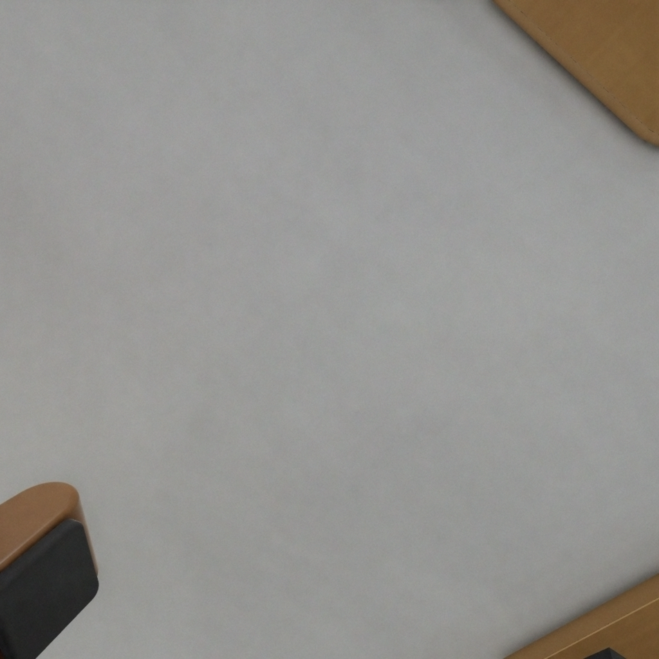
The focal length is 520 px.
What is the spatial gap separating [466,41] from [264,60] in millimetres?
46

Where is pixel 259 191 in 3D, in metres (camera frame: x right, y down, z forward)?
(-0.017, -0.034, 0.127)

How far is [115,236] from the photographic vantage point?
0.466 feet

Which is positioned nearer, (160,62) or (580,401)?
(580,401)

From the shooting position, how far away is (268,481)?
0.451 feet

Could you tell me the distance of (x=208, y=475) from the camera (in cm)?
14.3

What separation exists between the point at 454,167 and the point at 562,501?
7.7cm

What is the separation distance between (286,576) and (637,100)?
0.136m

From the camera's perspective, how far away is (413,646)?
0.131m

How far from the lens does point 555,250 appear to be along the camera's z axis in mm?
108

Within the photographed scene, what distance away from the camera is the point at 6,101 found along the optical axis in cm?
14.8

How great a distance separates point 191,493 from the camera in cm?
14.6

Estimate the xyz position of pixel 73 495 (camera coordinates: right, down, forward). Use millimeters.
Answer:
(-57, 37, 115)

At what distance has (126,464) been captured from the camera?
0.498 feet

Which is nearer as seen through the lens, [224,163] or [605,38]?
[605,38]

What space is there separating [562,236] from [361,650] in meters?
0.114

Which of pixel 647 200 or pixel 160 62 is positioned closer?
pixel 647 200

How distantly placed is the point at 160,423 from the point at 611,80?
13.3 centimetres

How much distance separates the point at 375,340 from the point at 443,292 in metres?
0.019

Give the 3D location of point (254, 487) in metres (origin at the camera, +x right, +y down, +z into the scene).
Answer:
(-0.020, 0.042, 0.139)

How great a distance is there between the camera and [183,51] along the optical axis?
0.129m
